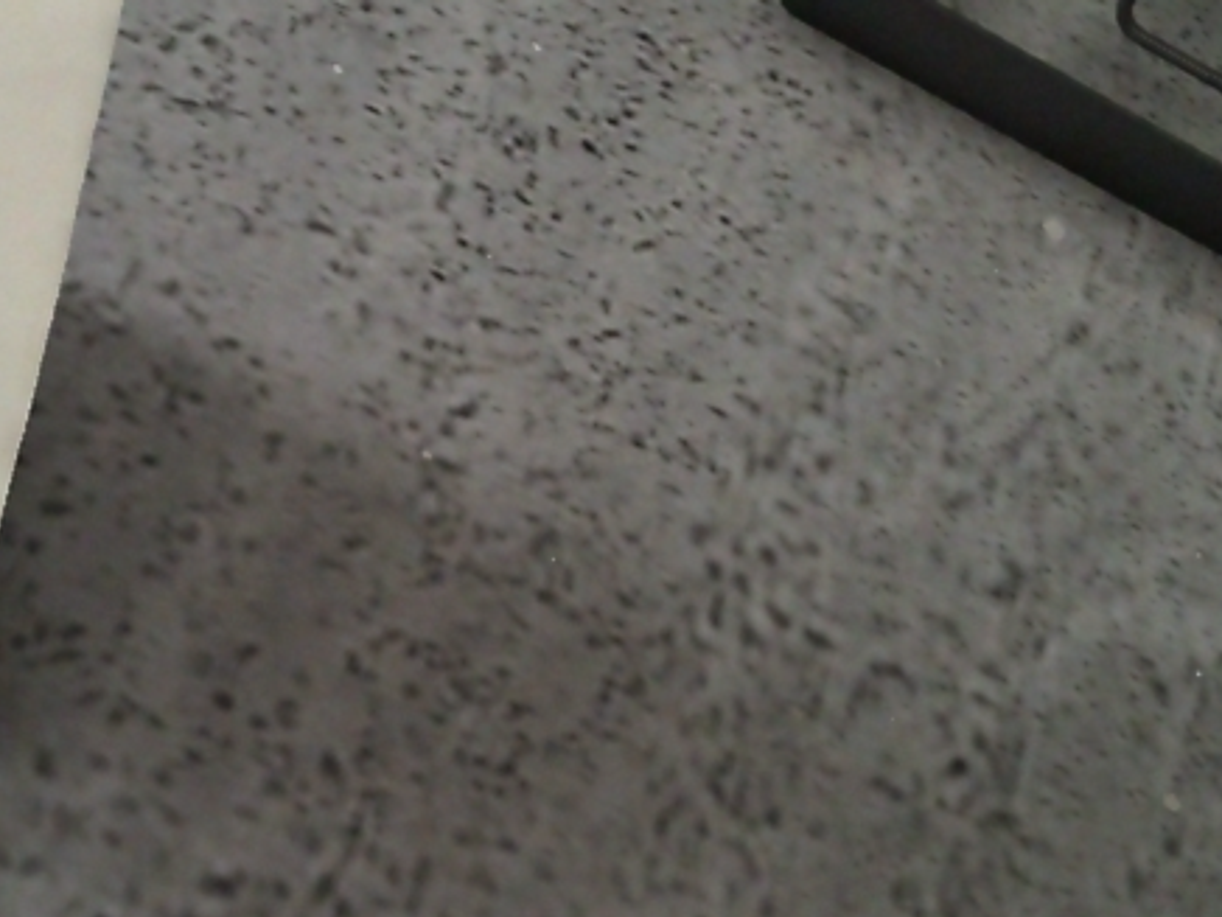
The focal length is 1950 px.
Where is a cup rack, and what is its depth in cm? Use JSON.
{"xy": [1044, 107], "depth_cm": 32.2}
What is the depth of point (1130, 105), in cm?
34.7
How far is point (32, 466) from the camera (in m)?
0.23
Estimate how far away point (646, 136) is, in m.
0.30
